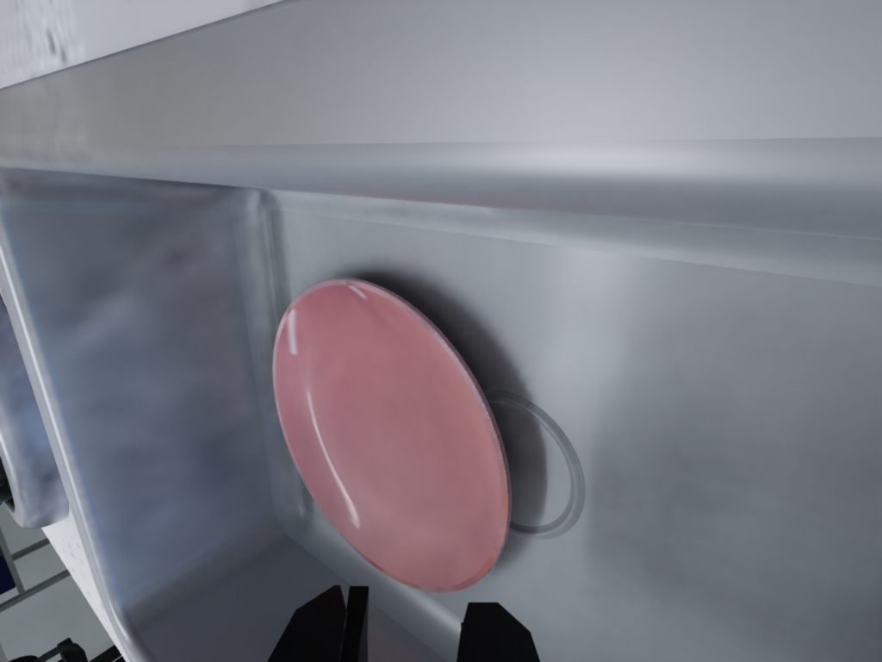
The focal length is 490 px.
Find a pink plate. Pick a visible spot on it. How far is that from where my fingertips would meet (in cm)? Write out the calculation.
Where the fingertips would meet: at (414, 625), depth ~ 9.1 cm
Pink plate: at (394, 461), depth ~ 15.4 cm
Ahead = object depth - fingertip depth = 15.4 - 9.1 = 6.3 cm
Right of the fingertips ~ -1.0 cm
Down from the fingertips ~ -1.4 cm
Total distance = sqrt(ahead**2 + right**2 + down**2) = sqrt(6.3**2 + (-1.0)**2 + (-1.4)**2) = 6.5 cm
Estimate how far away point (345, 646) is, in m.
0.07
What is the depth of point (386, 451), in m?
0.15
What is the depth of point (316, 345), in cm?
16.1
